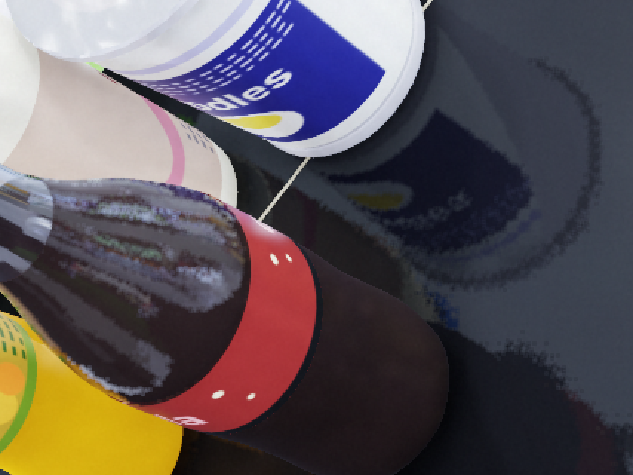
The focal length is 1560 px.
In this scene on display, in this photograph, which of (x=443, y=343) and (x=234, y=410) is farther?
(x=443, y=343)

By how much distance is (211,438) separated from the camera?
1.653 feet

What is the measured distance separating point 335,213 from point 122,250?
0.520 feet

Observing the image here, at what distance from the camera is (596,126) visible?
45.7cm

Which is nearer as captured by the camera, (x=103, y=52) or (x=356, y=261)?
(x=103, y=52)

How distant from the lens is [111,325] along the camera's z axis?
0.358 meters

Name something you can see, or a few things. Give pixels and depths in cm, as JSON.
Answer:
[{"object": "dark cola bottle", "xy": [177, 334], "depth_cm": 36.4}]

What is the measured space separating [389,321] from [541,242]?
5.6cm

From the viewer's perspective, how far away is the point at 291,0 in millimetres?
445

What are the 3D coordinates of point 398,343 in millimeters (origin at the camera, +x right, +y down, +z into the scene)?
(22, 29, 429)

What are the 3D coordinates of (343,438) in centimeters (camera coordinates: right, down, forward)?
(0.7, 5.5, 42.4)

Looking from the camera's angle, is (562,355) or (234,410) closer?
(234,410)

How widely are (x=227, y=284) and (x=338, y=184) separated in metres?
0.143

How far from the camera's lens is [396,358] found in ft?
1.401

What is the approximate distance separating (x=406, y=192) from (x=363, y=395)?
9.4cm

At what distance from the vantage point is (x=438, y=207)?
0.481m

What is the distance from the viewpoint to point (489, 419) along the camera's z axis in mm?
446

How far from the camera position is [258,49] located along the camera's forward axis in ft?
1.473
